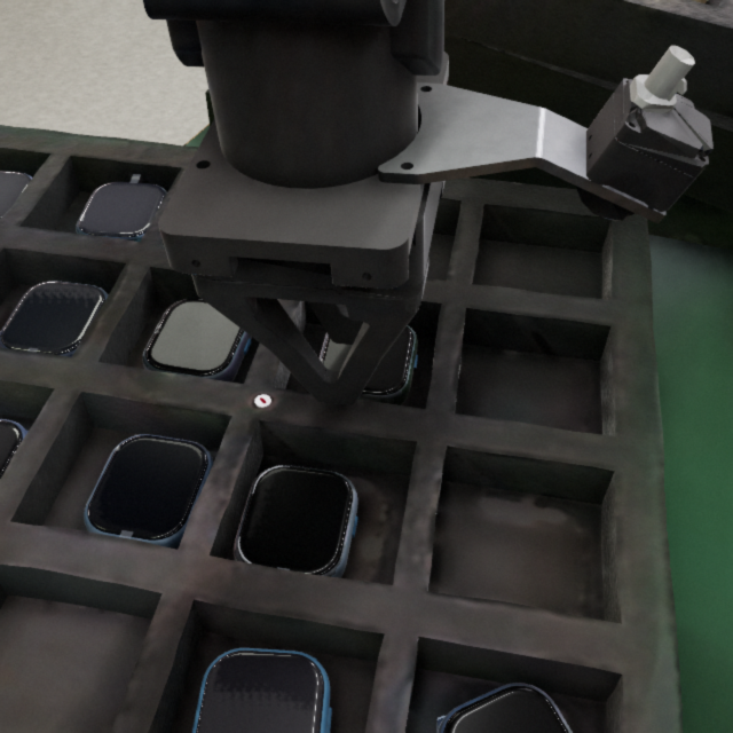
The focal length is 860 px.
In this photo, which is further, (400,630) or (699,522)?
(699,522)

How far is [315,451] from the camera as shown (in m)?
0.322

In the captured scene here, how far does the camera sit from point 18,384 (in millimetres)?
324

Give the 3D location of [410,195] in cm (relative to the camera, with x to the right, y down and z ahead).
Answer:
(1.1, -4.4, 22.3)

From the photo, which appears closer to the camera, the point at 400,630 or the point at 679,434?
the point at 400,630

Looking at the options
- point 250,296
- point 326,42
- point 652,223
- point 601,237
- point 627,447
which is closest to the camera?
point 326,42

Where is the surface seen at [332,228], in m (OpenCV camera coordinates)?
(-0.008, -0.035, 0.215)

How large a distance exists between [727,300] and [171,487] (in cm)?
27.9

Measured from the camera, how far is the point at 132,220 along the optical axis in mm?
403

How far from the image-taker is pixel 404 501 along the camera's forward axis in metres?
0.315

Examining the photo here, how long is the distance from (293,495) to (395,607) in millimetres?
57

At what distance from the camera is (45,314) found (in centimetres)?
35.9

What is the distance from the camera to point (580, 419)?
34.2cm

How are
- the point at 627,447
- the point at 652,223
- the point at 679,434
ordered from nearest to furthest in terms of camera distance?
the point at 627,447 < the point at 679,434 < the point at 652,223

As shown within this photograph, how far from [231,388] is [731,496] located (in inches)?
7.85

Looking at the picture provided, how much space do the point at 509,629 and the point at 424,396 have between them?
11.5 cm

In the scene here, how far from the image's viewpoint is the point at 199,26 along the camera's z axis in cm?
21.1

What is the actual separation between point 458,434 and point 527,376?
6.2 cm

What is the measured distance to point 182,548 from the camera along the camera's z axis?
27.6cm

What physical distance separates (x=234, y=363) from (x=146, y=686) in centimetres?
13.6

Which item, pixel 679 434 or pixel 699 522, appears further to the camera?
pixel 679 434

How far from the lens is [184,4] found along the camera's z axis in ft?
0.613

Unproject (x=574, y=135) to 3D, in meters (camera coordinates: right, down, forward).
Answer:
(0.058, -0.064, 0.240)
